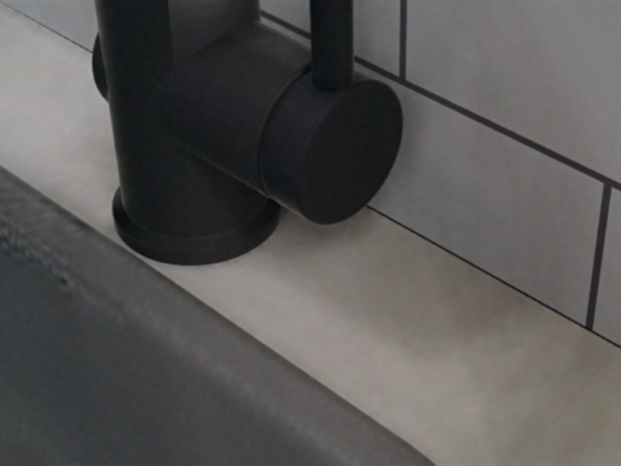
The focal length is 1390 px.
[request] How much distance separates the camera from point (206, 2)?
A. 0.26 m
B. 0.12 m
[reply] A
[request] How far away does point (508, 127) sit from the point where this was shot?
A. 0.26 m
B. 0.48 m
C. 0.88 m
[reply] A
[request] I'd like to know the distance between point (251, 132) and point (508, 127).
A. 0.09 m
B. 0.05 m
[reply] B
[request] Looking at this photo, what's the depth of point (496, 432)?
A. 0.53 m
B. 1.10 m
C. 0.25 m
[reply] C
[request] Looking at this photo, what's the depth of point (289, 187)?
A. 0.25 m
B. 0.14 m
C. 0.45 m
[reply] A
